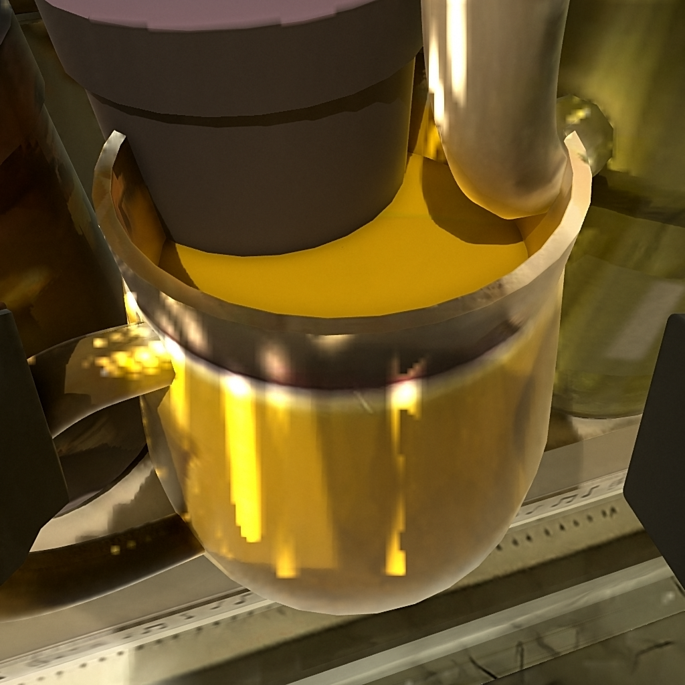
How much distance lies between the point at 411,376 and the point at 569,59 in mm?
58

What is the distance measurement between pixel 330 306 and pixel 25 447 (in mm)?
47

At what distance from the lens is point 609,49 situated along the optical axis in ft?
0.264

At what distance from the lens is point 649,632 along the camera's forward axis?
0.756 feet

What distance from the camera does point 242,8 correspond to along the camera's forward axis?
0.217ft

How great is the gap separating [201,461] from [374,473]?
0.029 m

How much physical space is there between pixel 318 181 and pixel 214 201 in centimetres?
1.7

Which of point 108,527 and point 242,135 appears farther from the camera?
point 108,527

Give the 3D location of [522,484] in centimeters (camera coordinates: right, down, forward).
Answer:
(3.5, 2.8, 10.6)

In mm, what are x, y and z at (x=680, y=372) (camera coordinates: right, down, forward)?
(35, 3, 57)

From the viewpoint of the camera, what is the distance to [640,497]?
0.065 metres

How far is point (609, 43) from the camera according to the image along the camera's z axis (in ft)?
0.262

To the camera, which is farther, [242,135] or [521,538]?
[521,538]

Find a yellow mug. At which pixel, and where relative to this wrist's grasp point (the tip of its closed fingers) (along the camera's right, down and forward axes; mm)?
(424, 342), offset (9, -8, -3)

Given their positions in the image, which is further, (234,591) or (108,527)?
(234,591)

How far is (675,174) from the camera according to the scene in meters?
0.087

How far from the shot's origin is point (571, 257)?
0.120 meters

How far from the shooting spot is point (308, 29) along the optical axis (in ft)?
0.222
